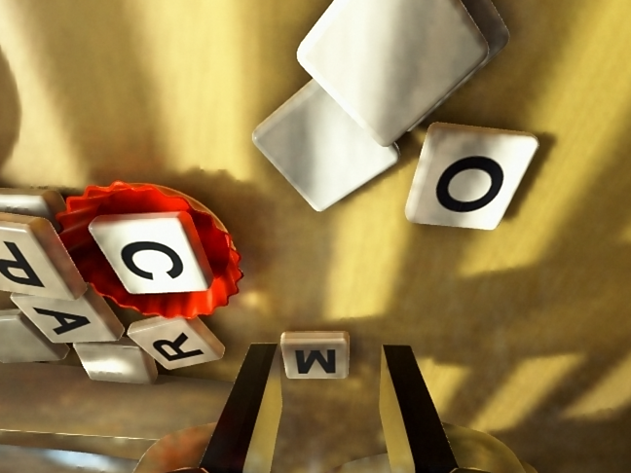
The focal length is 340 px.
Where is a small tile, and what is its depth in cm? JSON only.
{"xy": [315, 357], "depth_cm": 9.6}
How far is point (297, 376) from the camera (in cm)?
10.2
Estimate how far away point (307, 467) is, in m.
0.161
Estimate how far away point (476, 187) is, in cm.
6.2
